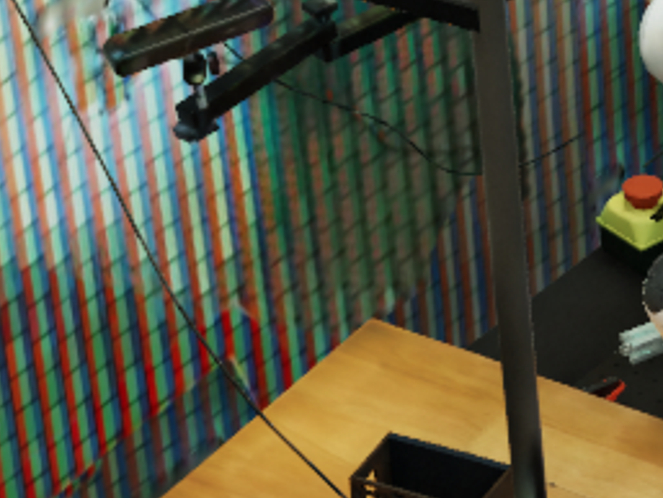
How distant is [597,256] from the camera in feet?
15.67

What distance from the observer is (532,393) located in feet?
11.72

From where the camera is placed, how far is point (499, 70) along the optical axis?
11.148 feet

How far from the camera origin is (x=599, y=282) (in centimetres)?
473.5

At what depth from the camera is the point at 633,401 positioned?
4.53 metres
